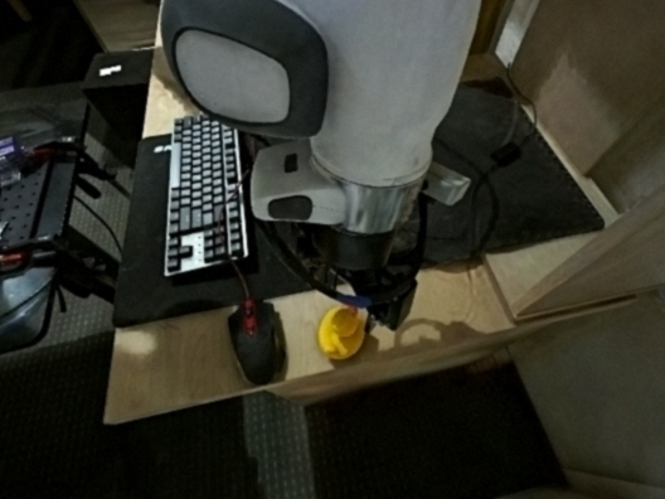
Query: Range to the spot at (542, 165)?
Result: I'd estimate 59.3 centimetres.
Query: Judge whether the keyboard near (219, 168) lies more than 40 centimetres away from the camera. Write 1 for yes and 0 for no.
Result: 1
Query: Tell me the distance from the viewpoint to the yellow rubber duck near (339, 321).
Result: I'd say 43.8 centimetres.
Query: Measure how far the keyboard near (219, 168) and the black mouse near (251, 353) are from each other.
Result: It's about 33.2 centimetres.
